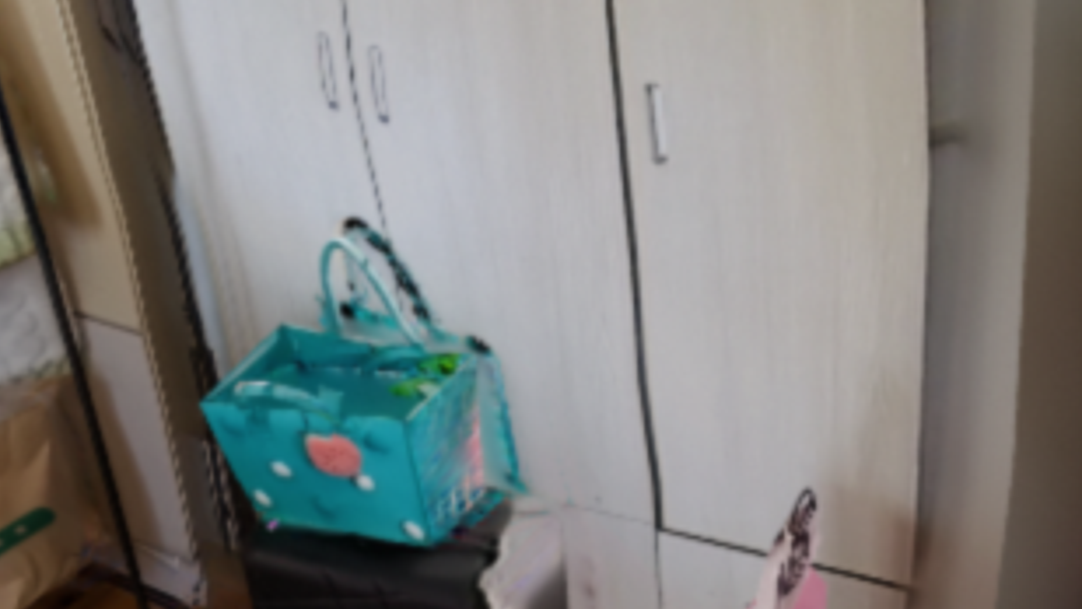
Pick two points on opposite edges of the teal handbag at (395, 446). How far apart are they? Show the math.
Actual size ≈ 33.8 cm
Edge pixels: (262, 343), (472, 506)
Size in the image = √((472 - 262)² + (506 - 343)²) = 266 px
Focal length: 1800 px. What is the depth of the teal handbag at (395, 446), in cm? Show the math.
Distance from the camera = focal length · actual size / size in the image = 1800 · 33.8 / 266 = 228.7 cm
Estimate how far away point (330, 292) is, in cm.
224.6
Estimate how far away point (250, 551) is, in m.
2.255
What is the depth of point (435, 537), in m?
2.188
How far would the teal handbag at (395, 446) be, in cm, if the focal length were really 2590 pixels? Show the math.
Distance from the camera = focal length · actual size / size in the image = 2590 · 33.8 / 266 = 329.1 cm
